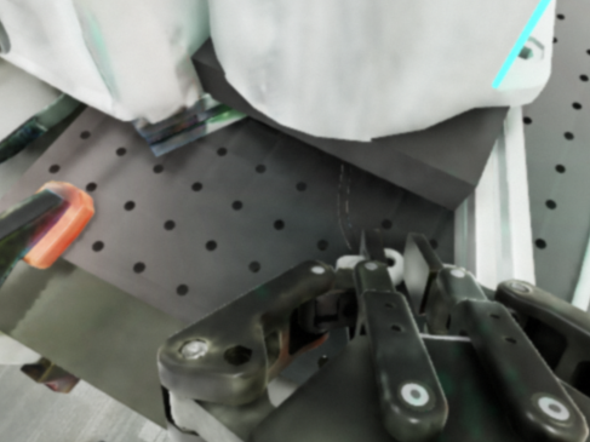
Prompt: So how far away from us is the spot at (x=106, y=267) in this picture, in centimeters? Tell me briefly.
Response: Relative to the camera, the spot at (x=106, y=267) sits at a depth of 17.4 cm.

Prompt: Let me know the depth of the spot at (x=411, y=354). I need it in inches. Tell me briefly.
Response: Looking through the camera, the spot at (x=411, y=354) is about 2.6 in away.

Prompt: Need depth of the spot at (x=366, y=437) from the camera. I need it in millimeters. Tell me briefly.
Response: The camera is separated from the spot at (x=366, y=437) by 57 mm.

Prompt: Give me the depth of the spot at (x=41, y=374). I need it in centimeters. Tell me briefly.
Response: The depth of the spot at (x=41, y=374) is 21.3 cm.

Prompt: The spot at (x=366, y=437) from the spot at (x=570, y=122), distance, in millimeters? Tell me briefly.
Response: The spot at (x=570, y=122) lies at a distance from the spot at (x=366, y=437) of about 227 mm.

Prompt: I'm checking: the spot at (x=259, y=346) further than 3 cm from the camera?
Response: Yes

